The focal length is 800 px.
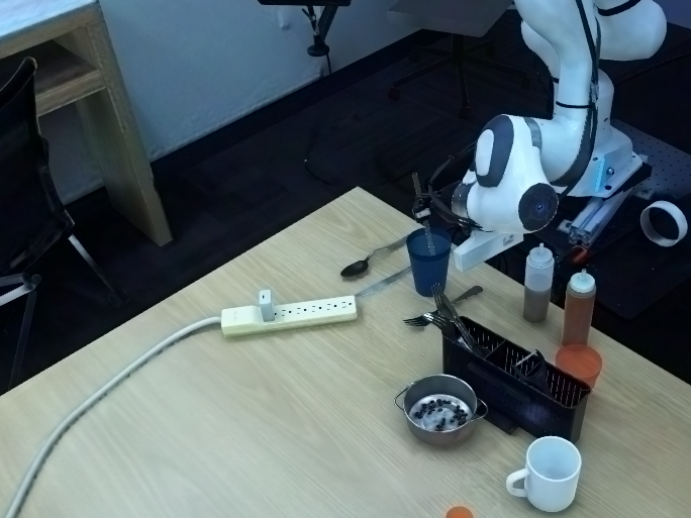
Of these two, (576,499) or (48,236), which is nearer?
(576,499)

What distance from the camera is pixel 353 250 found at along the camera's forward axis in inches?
65.96

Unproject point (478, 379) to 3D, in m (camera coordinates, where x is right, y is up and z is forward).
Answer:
(0.219, -0.199, 1.307)

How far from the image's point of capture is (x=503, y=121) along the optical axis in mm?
1182

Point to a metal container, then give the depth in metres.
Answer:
[455, 394], 1.347 metres

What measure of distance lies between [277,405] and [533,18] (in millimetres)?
749

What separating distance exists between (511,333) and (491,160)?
1.335 ft

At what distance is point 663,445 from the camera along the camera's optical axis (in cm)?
124.1

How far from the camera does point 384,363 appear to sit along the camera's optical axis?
4.695 ft

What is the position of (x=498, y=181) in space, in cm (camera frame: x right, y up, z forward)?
(22.7, 11.5, 118.0)

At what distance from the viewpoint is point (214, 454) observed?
4.314 ft

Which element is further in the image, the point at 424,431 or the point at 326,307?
the point at 326,307

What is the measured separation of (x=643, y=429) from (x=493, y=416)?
239 mm

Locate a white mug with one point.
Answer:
(562,462)

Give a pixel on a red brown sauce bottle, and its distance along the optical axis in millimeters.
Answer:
[577,319], 1352 millimeters

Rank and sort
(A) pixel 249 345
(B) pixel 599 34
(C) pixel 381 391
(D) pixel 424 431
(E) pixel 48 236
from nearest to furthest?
(B) pixel 599 34 → (D) pixel 424 431 → (C) pixel 381 391 → (A) pixel 249 345 → (E) pixel 48 236

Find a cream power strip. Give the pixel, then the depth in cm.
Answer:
(291, 314), 151.2 cm

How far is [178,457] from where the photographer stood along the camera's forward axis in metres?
1.317

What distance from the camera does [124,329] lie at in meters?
1.560

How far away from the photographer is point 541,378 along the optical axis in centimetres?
123.1

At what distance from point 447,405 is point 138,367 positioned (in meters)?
0.572
